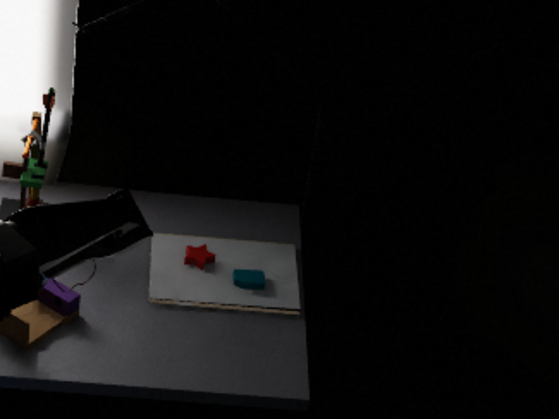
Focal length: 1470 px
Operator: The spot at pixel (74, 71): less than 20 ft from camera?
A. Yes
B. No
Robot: A
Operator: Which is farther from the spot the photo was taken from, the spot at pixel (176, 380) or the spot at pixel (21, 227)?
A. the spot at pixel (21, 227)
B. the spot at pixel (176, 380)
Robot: B
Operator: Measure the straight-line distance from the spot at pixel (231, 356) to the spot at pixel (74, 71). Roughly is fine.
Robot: 2 ft
